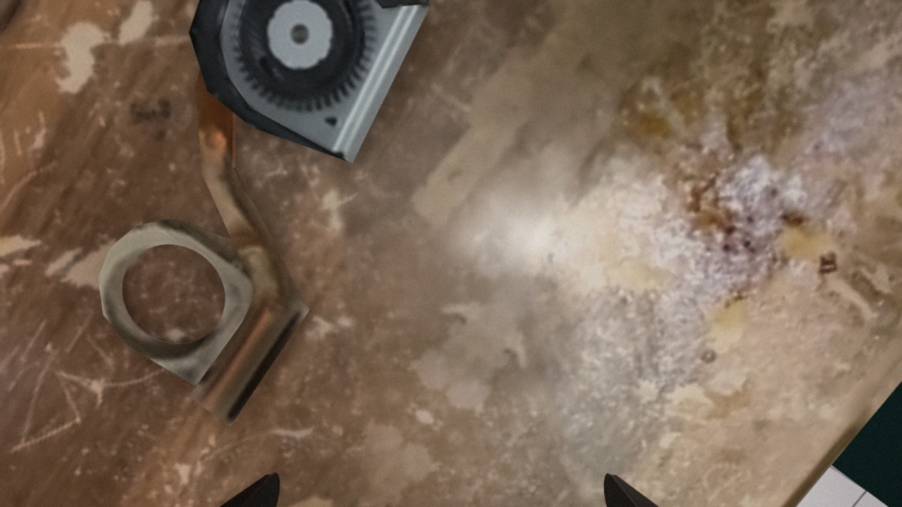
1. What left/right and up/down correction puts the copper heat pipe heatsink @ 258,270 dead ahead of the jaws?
5.7 cm to the left and 3.5 cm up
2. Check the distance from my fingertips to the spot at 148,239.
11.4 cm
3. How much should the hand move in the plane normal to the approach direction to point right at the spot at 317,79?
3.5 cm to the left and 9.0 cm up
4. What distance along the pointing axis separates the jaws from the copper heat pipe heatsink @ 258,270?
5.2 cm
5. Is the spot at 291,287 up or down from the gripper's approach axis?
up
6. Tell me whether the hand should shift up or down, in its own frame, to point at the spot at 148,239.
up
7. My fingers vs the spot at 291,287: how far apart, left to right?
4.7 cm to the left
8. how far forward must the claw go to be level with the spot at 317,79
4.6 cm
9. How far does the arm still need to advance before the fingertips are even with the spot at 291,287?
5.2 cm
